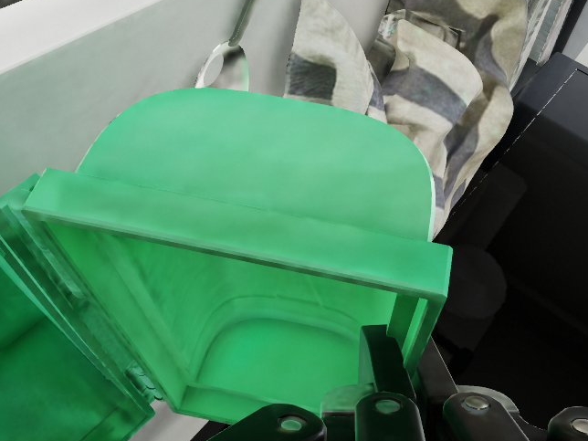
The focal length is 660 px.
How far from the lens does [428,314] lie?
0.113 metres

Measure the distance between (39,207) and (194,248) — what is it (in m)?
0.028

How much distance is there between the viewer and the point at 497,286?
0.489 metres

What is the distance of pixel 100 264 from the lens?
0.486ft

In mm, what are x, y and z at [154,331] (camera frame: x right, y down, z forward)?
(-40, 32, 192)

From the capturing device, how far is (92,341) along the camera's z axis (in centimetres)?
16.9

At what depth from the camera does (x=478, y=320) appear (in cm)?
46.7

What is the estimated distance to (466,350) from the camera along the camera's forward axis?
1.473 ft

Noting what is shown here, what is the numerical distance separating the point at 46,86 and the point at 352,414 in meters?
0.137

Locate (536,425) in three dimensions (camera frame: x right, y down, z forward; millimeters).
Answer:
(156, 132, 421)

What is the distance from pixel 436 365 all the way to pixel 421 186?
4.4 cm

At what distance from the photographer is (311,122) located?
5.26 inches

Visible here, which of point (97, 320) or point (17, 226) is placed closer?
point (17, 226)

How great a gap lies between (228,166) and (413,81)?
0.254 meters

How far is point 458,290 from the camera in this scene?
48.1 centimetres

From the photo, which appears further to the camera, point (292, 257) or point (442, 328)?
point (442, 328)

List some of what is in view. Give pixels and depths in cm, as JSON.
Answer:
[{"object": "spoon", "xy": [234, 53], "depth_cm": 27.1}]
